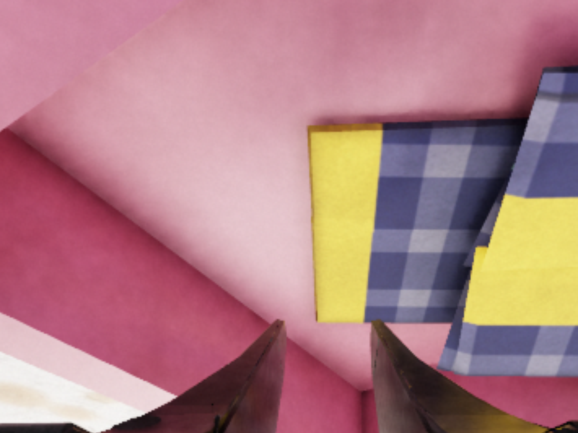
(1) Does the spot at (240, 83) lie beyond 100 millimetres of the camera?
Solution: yes
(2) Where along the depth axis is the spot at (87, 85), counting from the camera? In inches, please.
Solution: Somewhere near 5.9 inches.
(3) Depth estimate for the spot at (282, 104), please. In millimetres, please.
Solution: Its depth is about 148 millimetres.
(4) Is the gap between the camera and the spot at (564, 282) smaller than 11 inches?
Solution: yes
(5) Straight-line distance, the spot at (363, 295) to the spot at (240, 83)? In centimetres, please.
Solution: My estimate is 11.1 centimetres.
